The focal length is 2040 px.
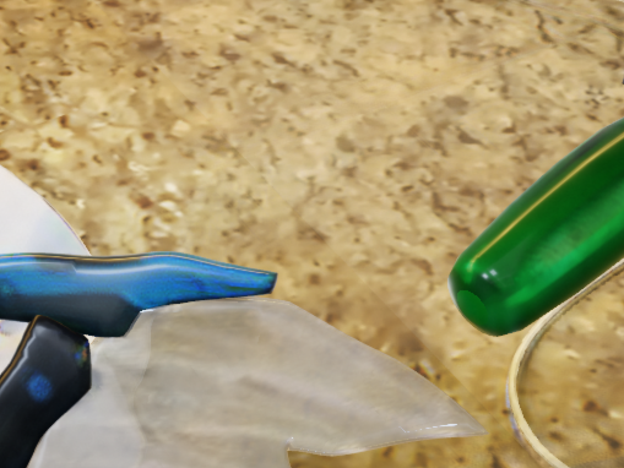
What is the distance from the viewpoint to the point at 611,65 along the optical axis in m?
0.761

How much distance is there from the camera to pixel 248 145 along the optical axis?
735mm

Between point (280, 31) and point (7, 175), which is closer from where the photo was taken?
point (7, 175)

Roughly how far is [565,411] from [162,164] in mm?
192

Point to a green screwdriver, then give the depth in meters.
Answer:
(571, 201), 0.397 meters

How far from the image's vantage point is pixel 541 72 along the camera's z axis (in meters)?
0.760

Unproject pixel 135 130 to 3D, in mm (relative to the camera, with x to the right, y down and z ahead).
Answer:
(-65, -38, 748)

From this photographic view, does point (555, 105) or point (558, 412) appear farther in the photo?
point (555, 105)

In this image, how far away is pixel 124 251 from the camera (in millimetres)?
689

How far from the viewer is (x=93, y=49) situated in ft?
2.609

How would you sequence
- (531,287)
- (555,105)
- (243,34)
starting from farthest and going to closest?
1. (243,34)
2. (555,105)
3. (531,287)

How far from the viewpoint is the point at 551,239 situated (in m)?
0.392

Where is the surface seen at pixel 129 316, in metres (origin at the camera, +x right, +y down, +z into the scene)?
(-0.041, 0.019, 0.460)

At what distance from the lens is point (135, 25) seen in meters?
0.808

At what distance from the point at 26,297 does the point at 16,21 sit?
1.223 ft

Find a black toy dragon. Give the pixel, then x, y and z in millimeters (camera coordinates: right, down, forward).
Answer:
(139, 415), at (-39, 41, 462)

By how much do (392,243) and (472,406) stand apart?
0.282 feet

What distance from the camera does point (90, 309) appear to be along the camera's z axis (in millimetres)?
460

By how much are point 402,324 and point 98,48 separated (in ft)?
0.692

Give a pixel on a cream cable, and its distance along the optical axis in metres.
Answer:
(555, 462), 0.584 metres
